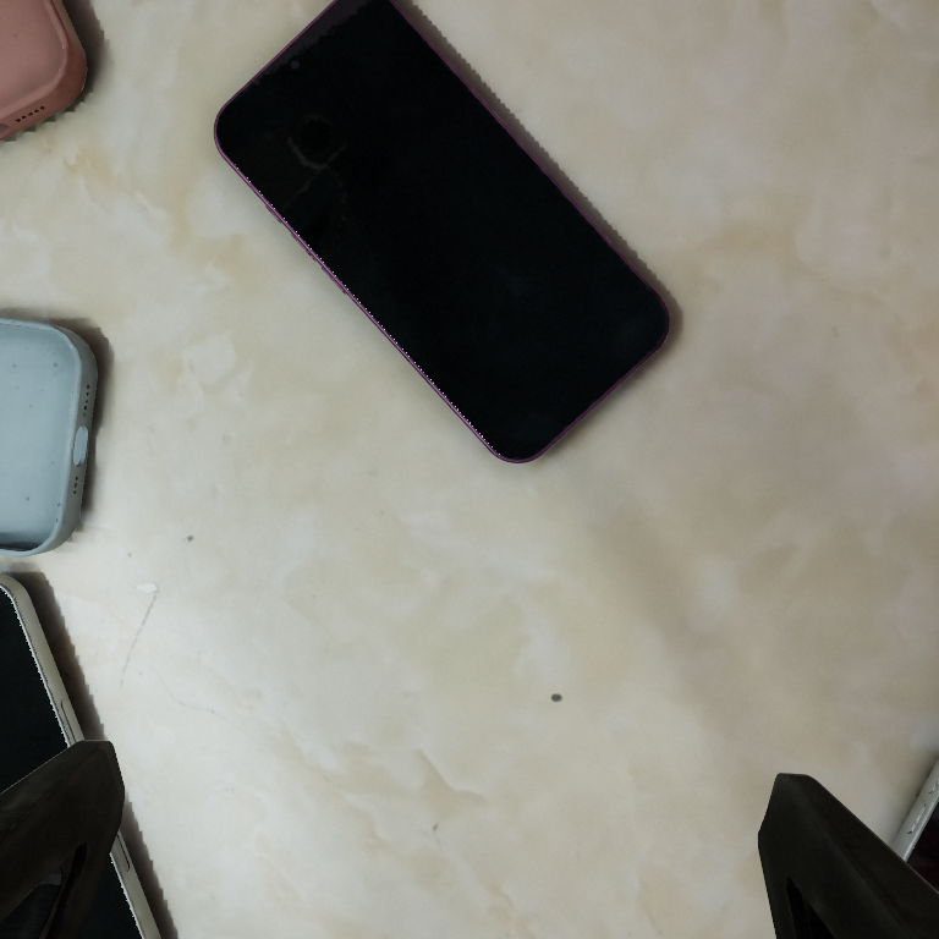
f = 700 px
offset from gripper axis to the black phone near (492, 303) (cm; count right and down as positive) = [1, -3]
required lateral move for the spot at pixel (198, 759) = left
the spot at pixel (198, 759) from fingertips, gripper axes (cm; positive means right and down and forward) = [-9, 11, 9]
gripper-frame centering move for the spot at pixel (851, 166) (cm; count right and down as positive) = [12, -7]
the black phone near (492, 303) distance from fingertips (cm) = 15
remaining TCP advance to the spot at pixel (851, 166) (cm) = 18
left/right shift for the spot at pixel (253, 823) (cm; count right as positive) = -7
